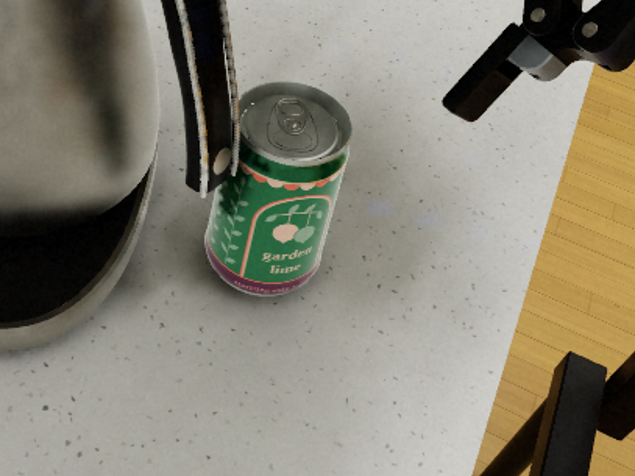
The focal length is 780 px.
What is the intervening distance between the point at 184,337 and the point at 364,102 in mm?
208

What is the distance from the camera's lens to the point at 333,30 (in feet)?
1.75

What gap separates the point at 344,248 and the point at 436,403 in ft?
0.30

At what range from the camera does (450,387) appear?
36.9 cm

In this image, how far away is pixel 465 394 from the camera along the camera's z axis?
1.209 feet

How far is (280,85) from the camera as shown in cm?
34.2

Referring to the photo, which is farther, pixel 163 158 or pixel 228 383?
pixel 163 158

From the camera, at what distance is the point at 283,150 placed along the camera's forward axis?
1.047 ft

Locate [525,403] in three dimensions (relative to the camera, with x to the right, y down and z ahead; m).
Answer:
(0.372, 0.298, 1.465)

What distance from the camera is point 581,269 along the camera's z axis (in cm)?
171.2

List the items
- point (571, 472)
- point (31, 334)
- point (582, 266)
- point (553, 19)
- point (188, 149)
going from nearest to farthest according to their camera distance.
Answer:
point (553, 19) < point (188, 149) < point (31, 334) < point (571, 472) < point (582, 266)

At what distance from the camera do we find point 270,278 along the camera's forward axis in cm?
36.4

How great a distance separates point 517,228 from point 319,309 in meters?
0.13

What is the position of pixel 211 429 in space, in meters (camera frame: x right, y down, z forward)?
(-0.045, 0.081, 0.330)

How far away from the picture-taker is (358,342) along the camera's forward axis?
1.228 feet

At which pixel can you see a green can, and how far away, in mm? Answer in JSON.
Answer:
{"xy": [248, 208], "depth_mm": 334}

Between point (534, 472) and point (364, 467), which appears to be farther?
point (534, 472)

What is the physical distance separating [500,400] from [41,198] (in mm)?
1252
